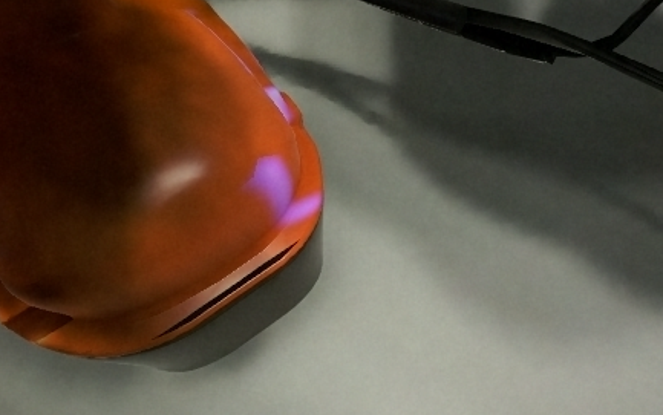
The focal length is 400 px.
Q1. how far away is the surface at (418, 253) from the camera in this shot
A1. about 14.5 cm

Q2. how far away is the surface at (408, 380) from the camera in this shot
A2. about 12.3 cm

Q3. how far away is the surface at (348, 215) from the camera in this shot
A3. about 15.3 cm

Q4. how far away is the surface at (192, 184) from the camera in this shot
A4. about 8.1 cm

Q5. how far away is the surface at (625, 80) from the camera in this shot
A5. about 19.3 cm

